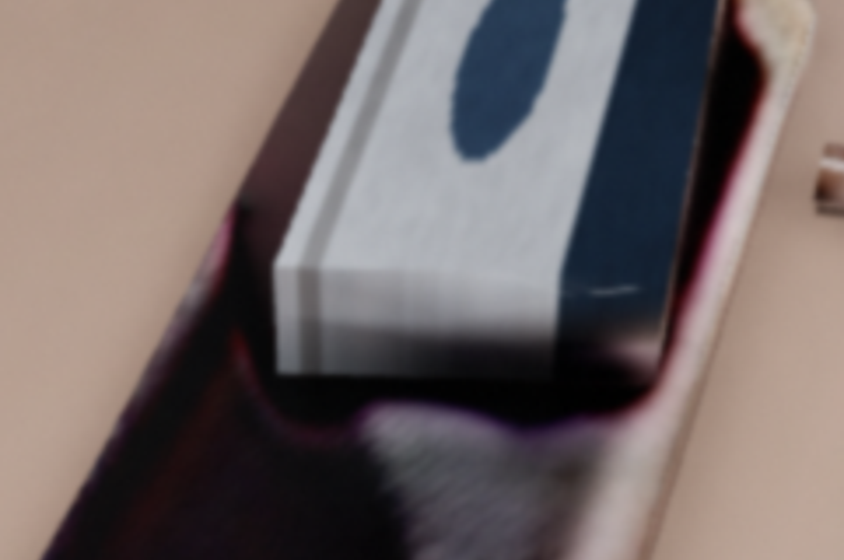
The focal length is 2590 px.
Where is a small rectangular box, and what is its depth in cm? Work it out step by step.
Position in the image: (492, 78)
Opposite edges: (346, 91), (696, 154)
Span in pixels = √((696 - 346)² + (154 - 91)²) = 356 px
True span ≈ 5.2 cm
Distance = focal length × true span / span in pixels = 2590 × 5.2 / 356 = 37.8 cm
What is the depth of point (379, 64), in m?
0.384
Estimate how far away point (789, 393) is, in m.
0.374
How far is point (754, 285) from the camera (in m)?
0.390
